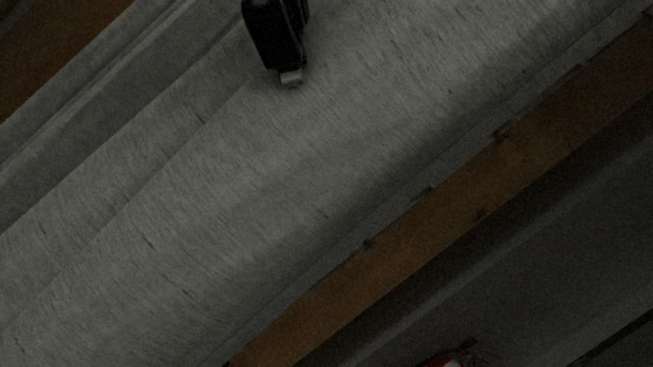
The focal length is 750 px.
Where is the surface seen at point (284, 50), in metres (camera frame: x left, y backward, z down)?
(0.030, -0.524, -0.093)

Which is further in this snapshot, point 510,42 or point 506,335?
point 506,335

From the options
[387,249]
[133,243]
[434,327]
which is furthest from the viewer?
[387,249]

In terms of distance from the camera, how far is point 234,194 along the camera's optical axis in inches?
22.63

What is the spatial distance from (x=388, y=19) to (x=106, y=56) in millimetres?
778

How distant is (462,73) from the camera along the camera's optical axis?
1.725ft

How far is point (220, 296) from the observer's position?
1.977ft

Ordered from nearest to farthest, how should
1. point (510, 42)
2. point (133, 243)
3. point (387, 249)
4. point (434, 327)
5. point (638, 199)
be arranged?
1. point (510, 42)
2. point (133, 243)
3. point (638, 199)
4. point (434, 327)
5. point (387, 249)

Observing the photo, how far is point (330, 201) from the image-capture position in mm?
567

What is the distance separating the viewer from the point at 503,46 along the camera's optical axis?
1.696 feet

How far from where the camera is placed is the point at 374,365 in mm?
2421

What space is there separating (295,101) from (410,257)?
1875mm

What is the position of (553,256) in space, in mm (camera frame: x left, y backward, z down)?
(-686, -2249, 222)

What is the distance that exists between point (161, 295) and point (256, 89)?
0.600 ft

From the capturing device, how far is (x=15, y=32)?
2235 millimetres

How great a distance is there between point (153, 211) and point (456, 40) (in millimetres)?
270

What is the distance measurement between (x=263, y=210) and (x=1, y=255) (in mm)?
336

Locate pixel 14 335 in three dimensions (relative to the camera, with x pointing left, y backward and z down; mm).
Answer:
(269, -643, 132)

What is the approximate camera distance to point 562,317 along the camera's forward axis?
7.725 ft

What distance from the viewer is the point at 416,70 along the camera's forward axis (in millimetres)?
532

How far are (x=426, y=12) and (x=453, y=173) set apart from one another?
2033 millimetres

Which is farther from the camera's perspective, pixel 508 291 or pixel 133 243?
pixel 508 291
